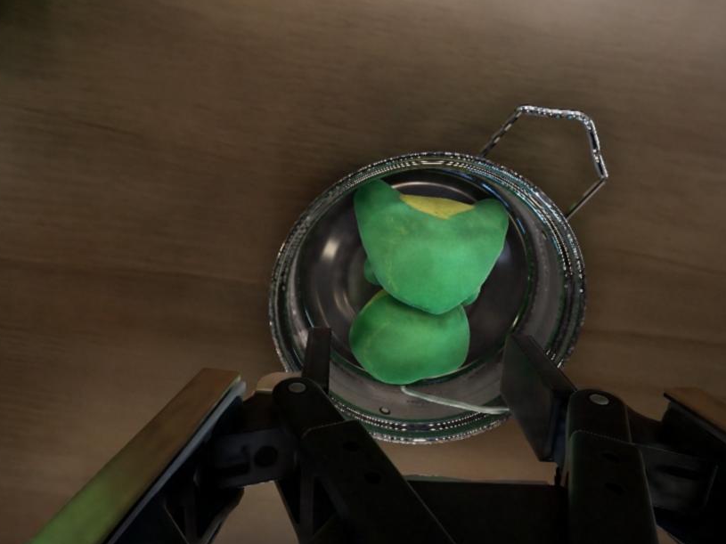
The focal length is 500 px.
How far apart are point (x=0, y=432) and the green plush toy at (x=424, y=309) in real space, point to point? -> Around 191 millimeters.
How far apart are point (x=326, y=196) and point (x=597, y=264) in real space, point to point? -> Around 107 millimeters.
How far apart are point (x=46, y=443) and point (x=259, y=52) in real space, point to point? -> Around 185 millimeters.
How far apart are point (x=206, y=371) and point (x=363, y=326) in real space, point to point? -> Around 64 millimeters.
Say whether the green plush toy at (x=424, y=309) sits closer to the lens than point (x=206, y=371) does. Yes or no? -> No.
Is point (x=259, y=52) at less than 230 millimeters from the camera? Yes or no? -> Yes.
